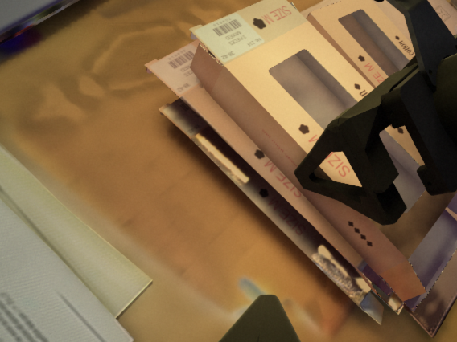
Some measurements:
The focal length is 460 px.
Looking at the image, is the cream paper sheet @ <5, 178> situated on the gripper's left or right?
left
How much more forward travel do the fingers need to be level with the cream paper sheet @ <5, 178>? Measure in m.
0.177
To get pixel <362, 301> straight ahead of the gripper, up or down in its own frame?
down
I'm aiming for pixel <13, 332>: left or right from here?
left
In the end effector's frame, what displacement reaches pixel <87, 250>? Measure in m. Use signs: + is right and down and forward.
[-0.125, 0.076, 0.162]
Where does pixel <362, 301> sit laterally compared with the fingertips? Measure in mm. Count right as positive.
59
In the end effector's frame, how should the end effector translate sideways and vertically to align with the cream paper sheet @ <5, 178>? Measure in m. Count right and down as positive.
[-0.177, 0.033]
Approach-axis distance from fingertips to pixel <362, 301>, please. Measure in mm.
186
